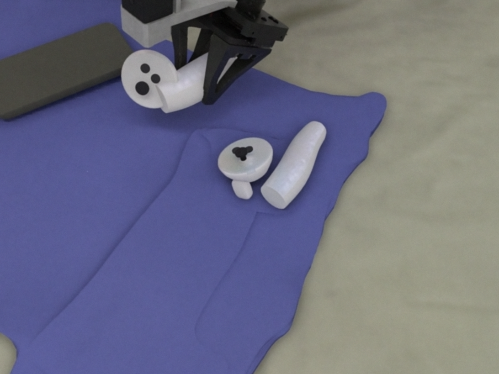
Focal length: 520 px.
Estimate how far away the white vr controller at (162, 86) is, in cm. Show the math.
Actual size: about 5.1 cm
Edges: (162, 109), (164, 56)
Size in pixels = sqrt((164 - 162)^2 + (109 - 56)^2) = 53 px
Depth = focal length * actual size / size in pixels = 520 * 5.1 / 53 = 50.0 cm
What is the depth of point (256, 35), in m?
0.455
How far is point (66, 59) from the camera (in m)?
0.584
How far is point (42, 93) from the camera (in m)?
0.558
